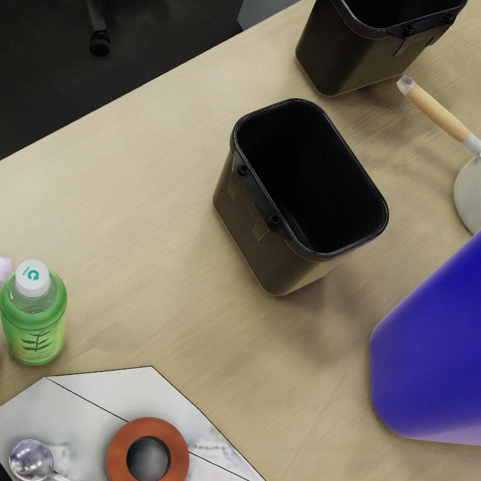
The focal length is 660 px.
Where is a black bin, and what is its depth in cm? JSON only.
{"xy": [406, 1], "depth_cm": 99.7}
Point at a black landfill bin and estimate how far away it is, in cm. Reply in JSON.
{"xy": [307, 224], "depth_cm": 88.8}
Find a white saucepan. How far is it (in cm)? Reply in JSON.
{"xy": [472, 205], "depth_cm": 91.9}
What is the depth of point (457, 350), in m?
0.620
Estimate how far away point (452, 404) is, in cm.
64.7
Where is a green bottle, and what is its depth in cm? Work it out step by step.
Pixel: (29, 297)
Opposite edges: (0, 312), (66, 312)
Size in pixels = 66 - 0 = 66 px
Physical size ≈ 6.3 cm
Depth = focal length · physical size / size in pixels = 660 · 6.3 / 66 = 63.0 cm
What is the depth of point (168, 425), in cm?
74.7
